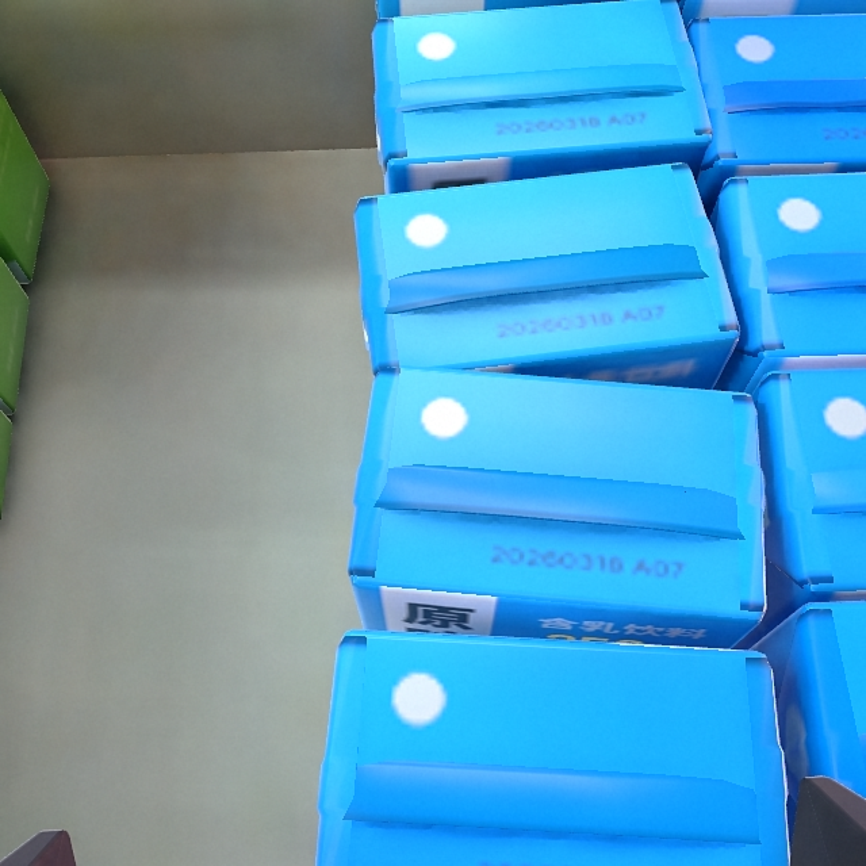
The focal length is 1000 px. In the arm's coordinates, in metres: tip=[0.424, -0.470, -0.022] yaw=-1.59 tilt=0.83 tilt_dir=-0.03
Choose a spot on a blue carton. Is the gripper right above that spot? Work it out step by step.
Blue carton: pixel (619, 290)
Spot straight below the gripper: (435, 859)
Offset right in the image ≈ 0.037 m
Offset up in the image ≈ 0.090 m
Image right, in the arm's axes = (cos(yaw), sin(yaw)) = (cos(-1.59), sin(-1.59)) = (-0.019, -1.000)
Image up, in the arm's axes = (-sin(yaw), cos(yaw)) = (1.000, -0.019)
Move = offset right * image right + offset up * image up = 0.037 * (-0.019, -1.000) + 0.090 * (1.000, -0.019) = (0.089, -0.039) m
Goal = tip + move = (0.424, -0.470) + (0.089, -0.039) = (0.513, -0.509) m
Distance to move = sqrt(0.089^2 + (-0.039)^2) = 0.097 m
Lined up (within 0.02 m)? 0.097 >= 0.02, so no
